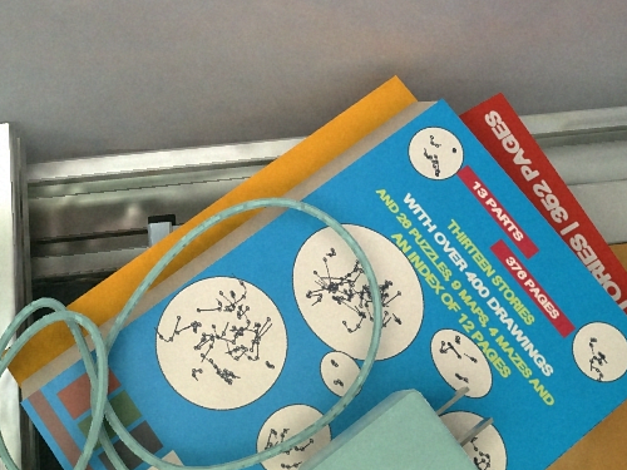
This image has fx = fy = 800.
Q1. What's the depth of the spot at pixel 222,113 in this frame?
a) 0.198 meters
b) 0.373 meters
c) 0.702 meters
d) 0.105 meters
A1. b

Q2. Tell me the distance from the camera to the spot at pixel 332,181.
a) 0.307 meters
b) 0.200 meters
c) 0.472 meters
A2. a

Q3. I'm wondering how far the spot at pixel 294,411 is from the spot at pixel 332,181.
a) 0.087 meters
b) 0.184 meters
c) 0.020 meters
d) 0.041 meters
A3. a

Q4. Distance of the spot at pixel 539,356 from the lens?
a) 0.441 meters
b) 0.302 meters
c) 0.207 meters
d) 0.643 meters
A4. b

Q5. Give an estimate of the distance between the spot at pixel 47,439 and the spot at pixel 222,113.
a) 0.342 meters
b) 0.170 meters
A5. b

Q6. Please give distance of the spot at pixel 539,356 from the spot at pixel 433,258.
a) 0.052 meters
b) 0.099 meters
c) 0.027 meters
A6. a

